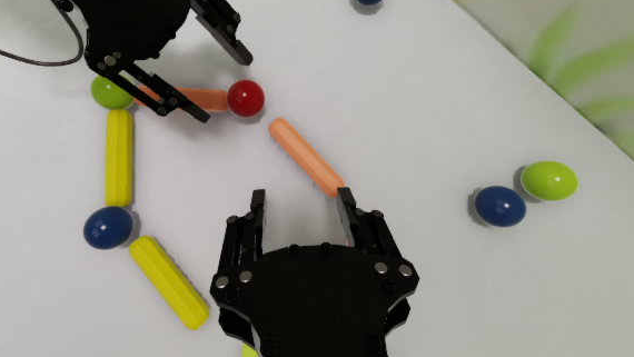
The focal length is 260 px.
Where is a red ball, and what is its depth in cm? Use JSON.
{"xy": [238, 95], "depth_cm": 21.0}
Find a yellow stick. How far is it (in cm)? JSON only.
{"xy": [121, 136], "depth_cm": 22.1}
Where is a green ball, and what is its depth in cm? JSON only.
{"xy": [537, 177], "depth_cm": 21.1}
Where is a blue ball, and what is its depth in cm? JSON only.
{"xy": [491, 209], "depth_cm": 20.4}
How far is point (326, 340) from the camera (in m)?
0.091
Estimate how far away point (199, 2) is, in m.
0.168
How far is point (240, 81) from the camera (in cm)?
21.5
